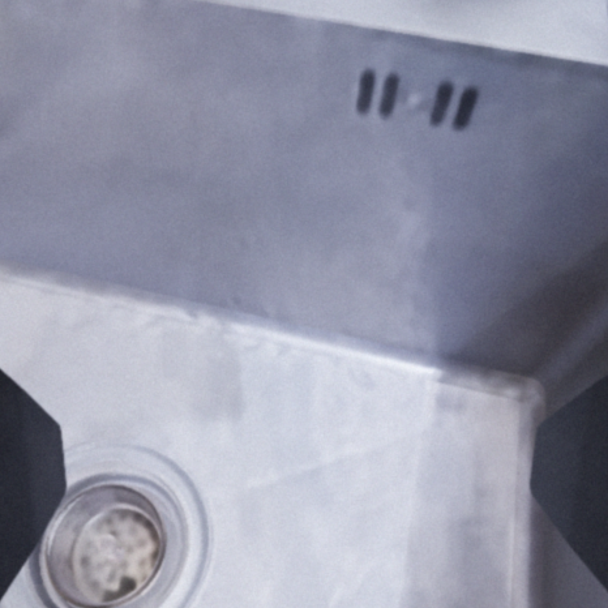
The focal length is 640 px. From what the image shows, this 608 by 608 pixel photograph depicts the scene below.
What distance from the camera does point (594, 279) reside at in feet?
0.998

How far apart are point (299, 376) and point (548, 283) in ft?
0.490

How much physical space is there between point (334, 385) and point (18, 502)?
12.15 inches

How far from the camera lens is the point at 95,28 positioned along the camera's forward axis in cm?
24.9

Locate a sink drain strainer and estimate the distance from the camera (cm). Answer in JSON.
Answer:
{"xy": [118, 572], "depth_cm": 36.7}

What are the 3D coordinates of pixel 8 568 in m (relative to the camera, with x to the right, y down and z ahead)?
(-0.037, 0.033, 0.077)

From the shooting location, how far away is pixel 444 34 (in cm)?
22.4

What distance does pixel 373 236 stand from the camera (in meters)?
0.312

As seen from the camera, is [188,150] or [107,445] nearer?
[188,150]

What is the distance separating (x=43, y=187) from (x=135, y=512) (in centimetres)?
20.0

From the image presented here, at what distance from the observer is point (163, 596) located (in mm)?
328

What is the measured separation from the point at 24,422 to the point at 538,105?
0.710 feet

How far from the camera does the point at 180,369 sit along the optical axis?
383mm

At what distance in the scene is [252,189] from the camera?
0.997 ft

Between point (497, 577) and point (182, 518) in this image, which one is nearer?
point (497, 577)

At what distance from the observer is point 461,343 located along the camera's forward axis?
368mm

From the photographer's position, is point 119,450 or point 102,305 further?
point 102,305

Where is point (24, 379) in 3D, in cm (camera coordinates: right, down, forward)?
(-16.9, 4.5, 37.5)
